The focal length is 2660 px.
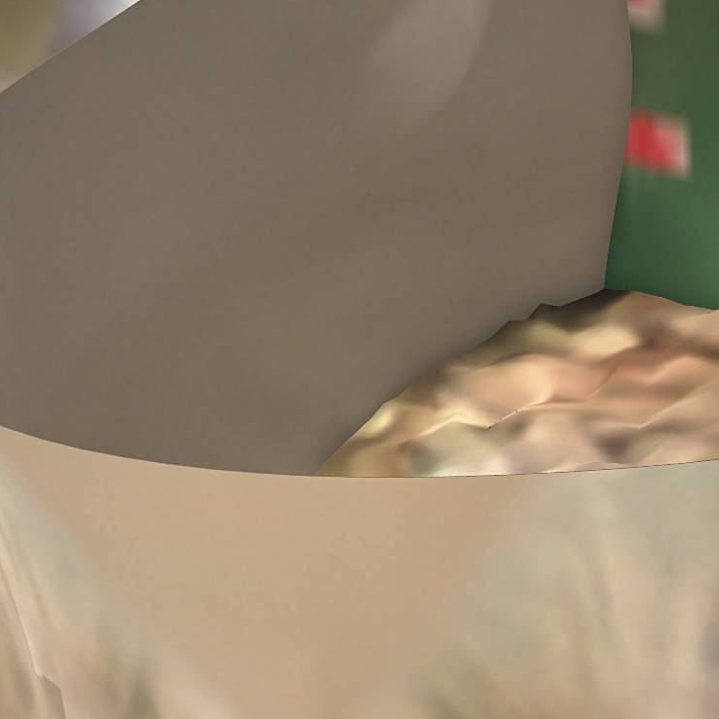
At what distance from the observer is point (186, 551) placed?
341mm

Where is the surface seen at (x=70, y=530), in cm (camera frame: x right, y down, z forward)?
(-3.8, 2.3, 35.4)

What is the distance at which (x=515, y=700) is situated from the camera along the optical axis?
0.34 metres

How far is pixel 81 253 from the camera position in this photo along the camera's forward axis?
1.552 feet

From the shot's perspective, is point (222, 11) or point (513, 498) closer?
point (513, 498)

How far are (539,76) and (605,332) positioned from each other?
0.06 meters

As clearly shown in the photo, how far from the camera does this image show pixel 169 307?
1.626ft

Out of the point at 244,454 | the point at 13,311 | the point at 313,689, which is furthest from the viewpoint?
the point at 244,454

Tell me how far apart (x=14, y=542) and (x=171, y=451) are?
0.461 feet

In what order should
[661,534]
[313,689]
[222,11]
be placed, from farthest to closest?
[222,11], [313,689], [661,534]

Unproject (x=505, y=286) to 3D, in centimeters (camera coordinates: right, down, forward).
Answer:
(3.1, -1.6, 56.8)

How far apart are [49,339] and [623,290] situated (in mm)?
151

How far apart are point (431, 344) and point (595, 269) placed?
0.04 m

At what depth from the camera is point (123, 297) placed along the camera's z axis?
48.4cm

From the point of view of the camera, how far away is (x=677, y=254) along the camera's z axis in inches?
21.69

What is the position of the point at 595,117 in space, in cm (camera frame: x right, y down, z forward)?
(4.8, -4.9, 54.4)

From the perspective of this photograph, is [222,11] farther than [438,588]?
Yes

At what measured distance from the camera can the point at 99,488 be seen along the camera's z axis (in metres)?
0.34

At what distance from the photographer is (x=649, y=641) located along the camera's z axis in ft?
1.07

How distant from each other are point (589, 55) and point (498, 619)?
23.0 cm

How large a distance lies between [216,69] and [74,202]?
0.150ft

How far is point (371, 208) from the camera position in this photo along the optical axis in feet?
1.77

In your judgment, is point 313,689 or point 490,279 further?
point 490,279
